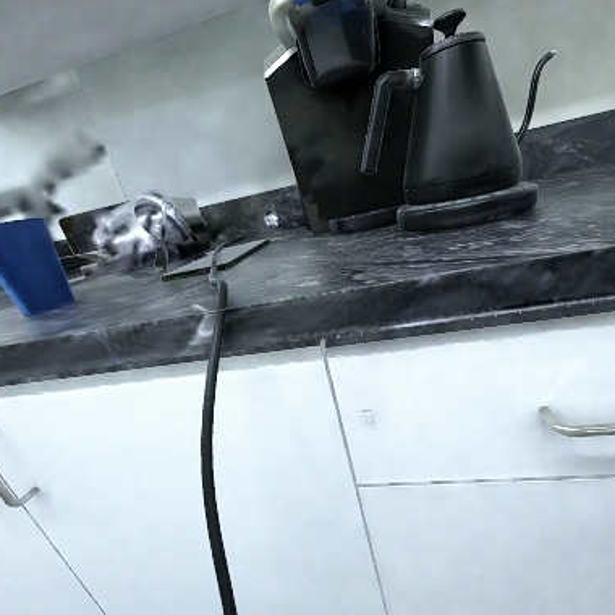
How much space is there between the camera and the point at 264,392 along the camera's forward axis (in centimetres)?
30.7

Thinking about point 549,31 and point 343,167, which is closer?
point 343,167

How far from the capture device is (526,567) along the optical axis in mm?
323

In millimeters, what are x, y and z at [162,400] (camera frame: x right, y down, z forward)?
(-141, 94, 335)

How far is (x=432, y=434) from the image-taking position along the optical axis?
0.29m

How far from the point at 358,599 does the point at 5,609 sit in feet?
2.03

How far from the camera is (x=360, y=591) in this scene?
388mm

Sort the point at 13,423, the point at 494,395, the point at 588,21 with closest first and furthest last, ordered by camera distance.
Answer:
the point at 494,395, the point at 13,423, the point at 588,21

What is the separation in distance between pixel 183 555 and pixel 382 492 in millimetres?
290

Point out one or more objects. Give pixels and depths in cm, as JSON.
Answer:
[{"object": "kettle lid", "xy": [447, 18], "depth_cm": 37.3}, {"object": "black gooseneck kettle", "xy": [476, 120], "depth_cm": 36.4}, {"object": "power cord", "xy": [209, 402], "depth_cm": 23.7}, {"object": "blue cup", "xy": [31, 261], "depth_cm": 44.3}]

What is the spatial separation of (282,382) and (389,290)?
0.428 feet

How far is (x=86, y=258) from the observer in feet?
2.13

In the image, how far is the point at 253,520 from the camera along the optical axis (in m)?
0.38

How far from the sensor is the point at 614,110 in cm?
63.0

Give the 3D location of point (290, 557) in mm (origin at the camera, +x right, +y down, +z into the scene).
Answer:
(-18, 302, 388)

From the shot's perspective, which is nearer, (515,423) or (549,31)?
(515,423)

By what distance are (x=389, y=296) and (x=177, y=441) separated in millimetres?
271

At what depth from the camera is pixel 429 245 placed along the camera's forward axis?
32.0 cm
